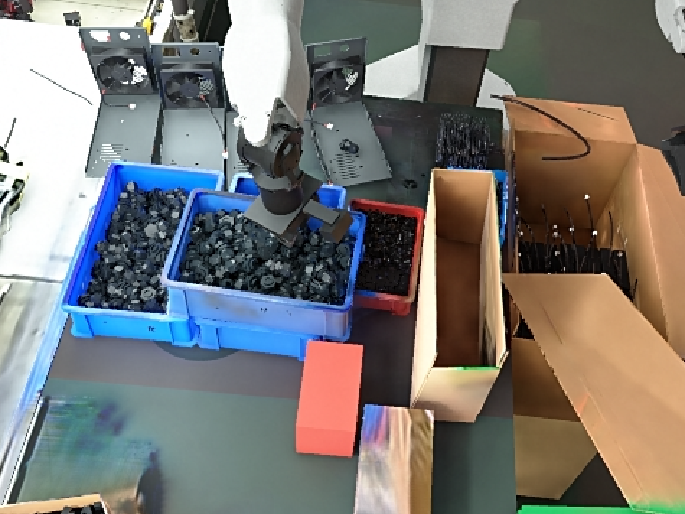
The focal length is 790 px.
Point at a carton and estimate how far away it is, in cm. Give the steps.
Location: (400, 478)
Endpoints: (356, 489), (431, 496)
Size in the image = sqrt((431 - 356)^2 + (496 - 489)^2) = 75 px
Actual size ≈ 9.7 cm
Distance = focal length * actual size / size in the image = 790 * 9.7 / 75 = 102.2 cm
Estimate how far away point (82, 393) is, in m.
1.160
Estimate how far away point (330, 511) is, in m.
1.097
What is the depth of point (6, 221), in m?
1.323
